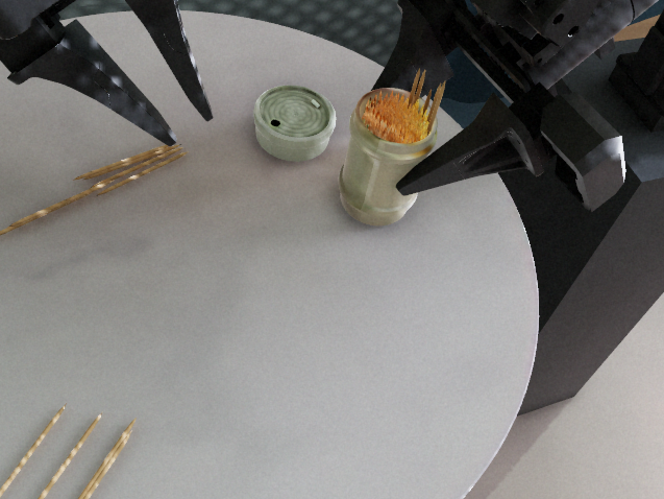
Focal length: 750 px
more remote of the toothpick holder @ (378, 161) and the light green round lid @ (294, 108) = The light green round lid.
depth at the spot at pixel (427, 110) = 41.5 cm.
the spot at pixel (523, 114) distance from lens = 38.5 cm.
shallower of the spot at pixel (552, 283) and the spot at pixel (133, 112) = The spot at pixel (133, 112).
the toothpick holder @ (378, 161) to the light green round lid @ (294, 108) straight line = 9.4 cm.
the spot at pixel (10, 42) camera depth = 33.0 cm.
the spot at pixel (549, 379) depth from viewpoint = 78.9 cm.
the spot at pixel (552, 283) to the spot at pixel (523, 114) dist = 28.0 cm.
